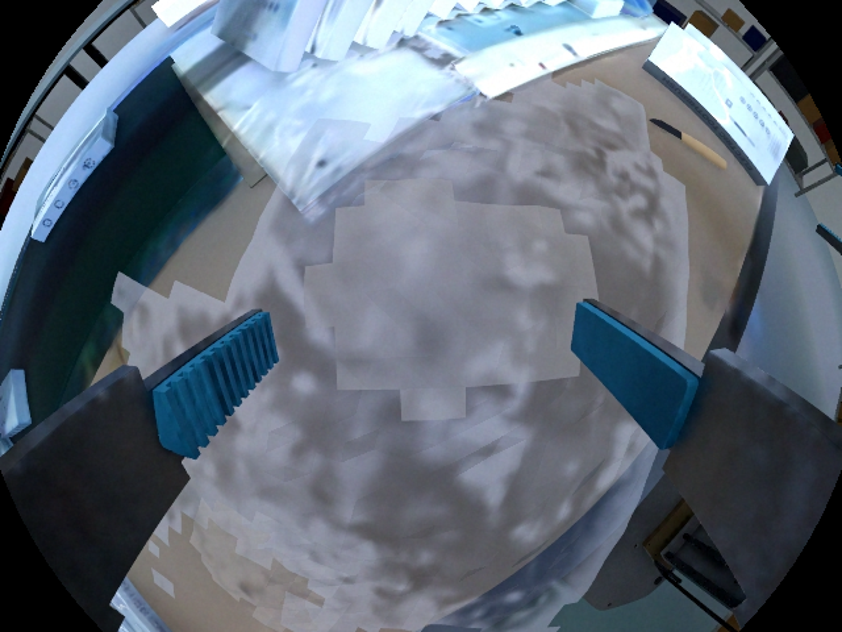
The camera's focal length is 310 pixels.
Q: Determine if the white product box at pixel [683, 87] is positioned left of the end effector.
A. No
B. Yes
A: A
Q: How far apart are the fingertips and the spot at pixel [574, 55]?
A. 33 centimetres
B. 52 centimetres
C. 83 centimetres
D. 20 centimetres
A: A
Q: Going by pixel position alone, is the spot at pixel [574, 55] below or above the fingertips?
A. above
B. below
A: A
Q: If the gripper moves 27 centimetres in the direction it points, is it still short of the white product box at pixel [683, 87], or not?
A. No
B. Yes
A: A
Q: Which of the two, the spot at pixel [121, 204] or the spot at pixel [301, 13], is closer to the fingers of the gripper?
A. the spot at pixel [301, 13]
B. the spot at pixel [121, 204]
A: A
